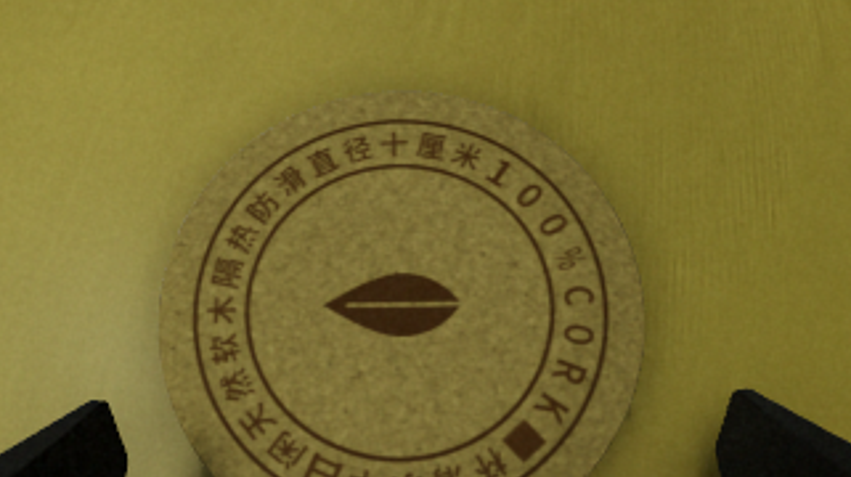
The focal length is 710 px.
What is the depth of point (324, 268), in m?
0.141
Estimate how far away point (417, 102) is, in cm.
15.8
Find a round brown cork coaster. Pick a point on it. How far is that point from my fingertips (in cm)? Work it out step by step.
Where the fingertips would meet: pixel (420, 438), depth ≈ 10.6 cm
Round brown cork coaster: pixel (454, 276), depth ≈ 14.1 cm
Ahead = object depth - fingertip depth = 14.1 - 10.6 = 3.5 cm
Right of the fingertips ≈ 0.6 cm
Down from the fingertips ≈ -2.1 cm
Distance = √(ahead² + right² + down²) = √(3.5² + 0.6² + (-2.1)²) = 4.1 cm
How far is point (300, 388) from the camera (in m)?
0.131
